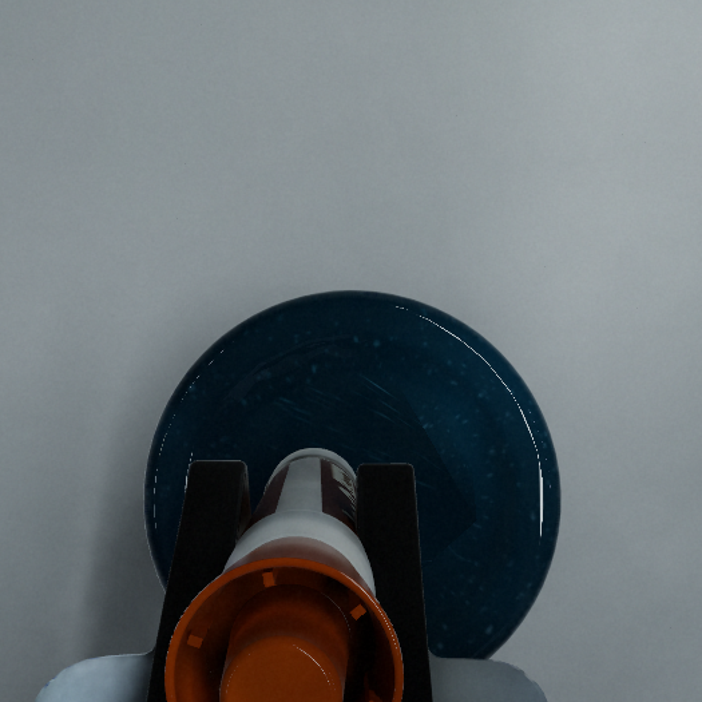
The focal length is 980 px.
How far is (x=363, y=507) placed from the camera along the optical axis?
116mm

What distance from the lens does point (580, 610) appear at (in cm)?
31.1

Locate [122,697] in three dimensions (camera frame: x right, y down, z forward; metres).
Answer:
(-0.023, 0.035, 0.100)

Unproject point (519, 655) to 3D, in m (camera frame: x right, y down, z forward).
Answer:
(0.053, 0.096, 0.311)

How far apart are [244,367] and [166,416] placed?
21mm

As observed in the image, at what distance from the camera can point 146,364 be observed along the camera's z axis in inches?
12.29

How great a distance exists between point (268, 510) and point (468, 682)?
1.23 inches

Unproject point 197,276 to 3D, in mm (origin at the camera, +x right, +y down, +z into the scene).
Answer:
(-49, -24, 313)

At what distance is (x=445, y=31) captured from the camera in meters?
0.314

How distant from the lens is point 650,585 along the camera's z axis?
12.27 inches

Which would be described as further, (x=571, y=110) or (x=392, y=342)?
(x=571, y=110)

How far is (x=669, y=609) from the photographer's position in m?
0.311

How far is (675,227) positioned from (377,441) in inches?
5.76

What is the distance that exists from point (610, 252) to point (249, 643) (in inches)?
10.29

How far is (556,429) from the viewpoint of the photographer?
312 mm

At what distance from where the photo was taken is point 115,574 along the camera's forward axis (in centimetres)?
31.1

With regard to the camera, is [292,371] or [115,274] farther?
[115,274]

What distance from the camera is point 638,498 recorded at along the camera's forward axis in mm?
312

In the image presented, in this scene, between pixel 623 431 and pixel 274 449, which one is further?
pixel 623 431

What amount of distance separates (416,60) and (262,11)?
5.2cm

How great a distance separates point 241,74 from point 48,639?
19.0 centimetres
